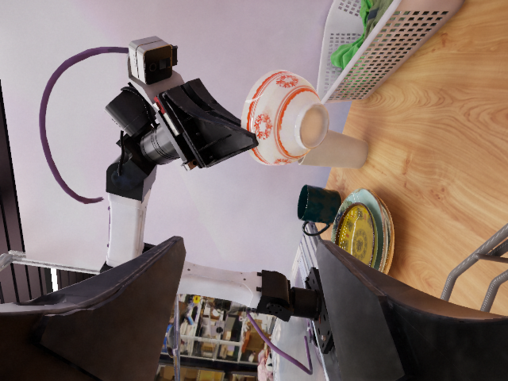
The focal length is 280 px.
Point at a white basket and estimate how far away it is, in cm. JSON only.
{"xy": [343, 20], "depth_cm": 66.6}
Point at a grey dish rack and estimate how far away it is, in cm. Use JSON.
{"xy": [490, 245], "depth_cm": 17.0}
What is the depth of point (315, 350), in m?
0.644
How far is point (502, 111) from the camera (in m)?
0.284
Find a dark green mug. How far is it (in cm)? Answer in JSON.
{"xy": [311, 201], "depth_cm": 63.1}
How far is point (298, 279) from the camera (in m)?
0.874
